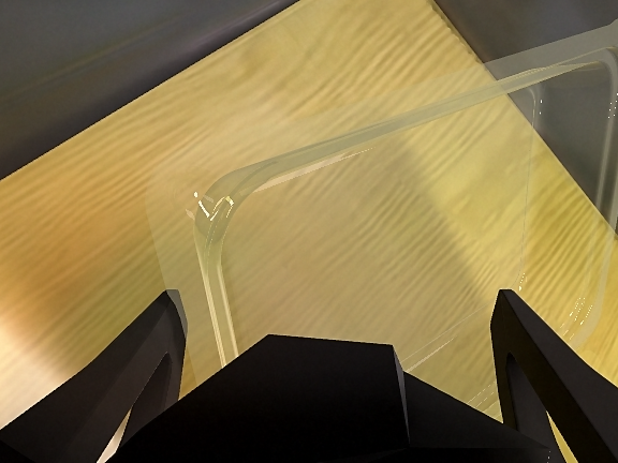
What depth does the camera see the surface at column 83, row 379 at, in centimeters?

10.5 centimeters.

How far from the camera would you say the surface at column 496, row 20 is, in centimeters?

37.6 centimeters.

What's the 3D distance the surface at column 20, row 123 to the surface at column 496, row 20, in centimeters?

29.0 centimeters.

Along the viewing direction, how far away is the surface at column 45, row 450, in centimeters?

8.8 centimeters.

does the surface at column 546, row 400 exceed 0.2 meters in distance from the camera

Nope.

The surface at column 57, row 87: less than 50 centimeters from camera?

Yep.

